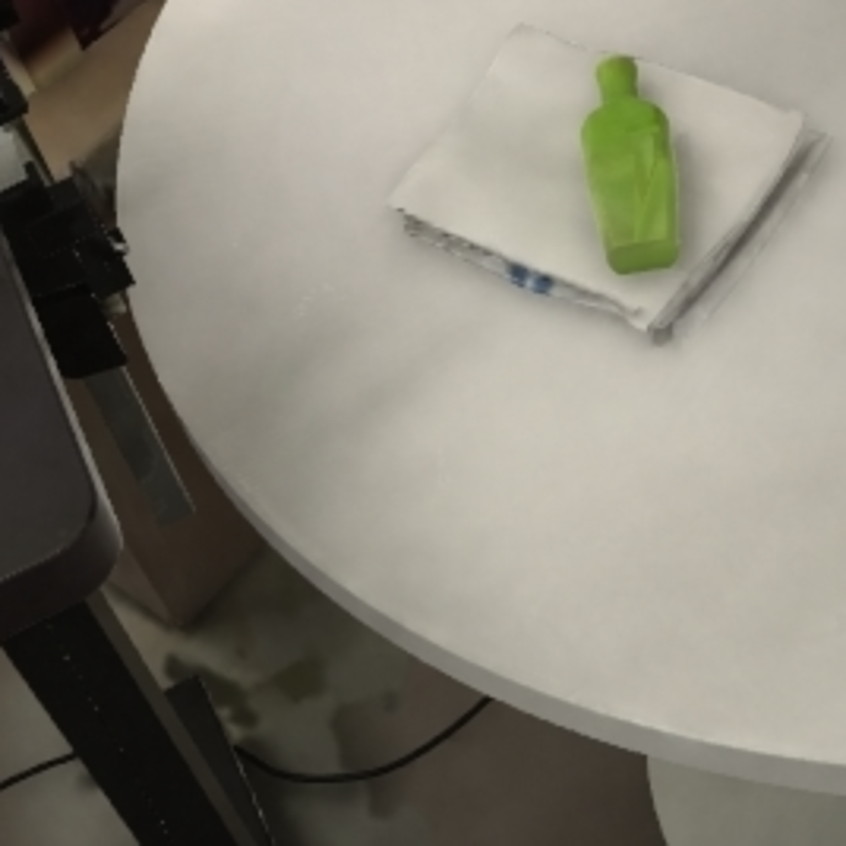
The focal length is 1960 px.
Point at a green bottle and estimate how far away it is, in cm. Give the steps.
Pixel: (639, 238)
Edges: (584, 170), (674, 157)
Size in the image = √((674 - 584)² + (170 - 157)²) = 91 px
Real size ≈ 4.3 cm
Depth = focal length × real size / size in the image = 1960 × 4.3 / 91 = 92.6 cm
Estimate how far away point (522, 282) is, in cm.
93.7
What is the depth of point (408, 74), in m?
1.07
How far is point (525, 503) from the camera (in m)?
0.86
